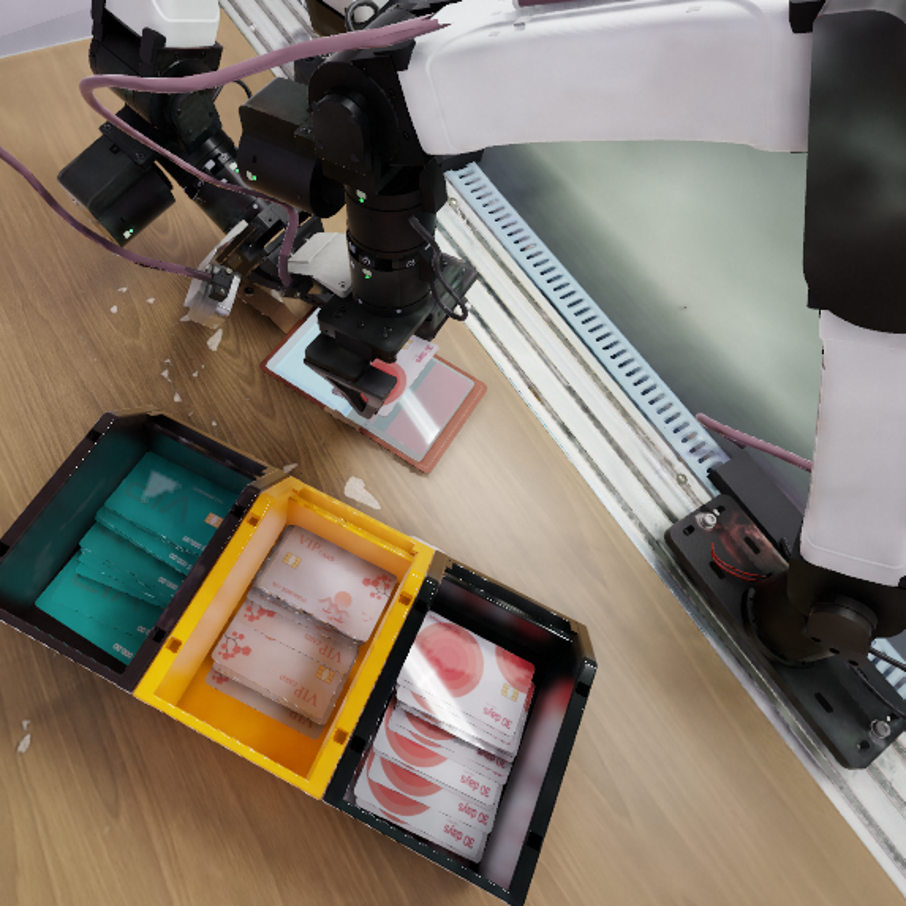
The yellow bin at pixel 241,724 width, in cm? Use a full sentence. The breadth of the yellow bin at pixel 241,724 is about 12.0 cm.
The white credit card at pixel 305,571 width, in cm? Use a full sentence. The breadth of the white credit card at pixel 305,571 is about 5.3 cm.
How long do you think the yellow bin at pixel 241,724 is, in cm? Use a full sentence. The longest side of the yellow bin at pixel 241,724 is approximately 18.0 cm.
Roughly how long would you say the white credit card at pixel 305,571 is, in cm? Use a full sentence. Lengthwise, the white credit card at pixel 305,571 comes in at around 8.5 cm.
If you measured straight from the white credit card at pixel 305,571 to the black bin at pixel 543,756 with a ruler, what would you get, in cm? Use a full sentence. Measured in 3D, the distance from the white credit card at pixel 305,571 to the black bin at pixel 543,756 is 19.7 cm.
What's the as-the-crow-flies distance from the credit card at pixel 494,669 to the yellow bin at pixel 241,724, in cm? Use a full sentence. Measured point to point, the credit card at pixel 494,669 and the yellow bin at pixel 241,724 are 17.5 cm apart.
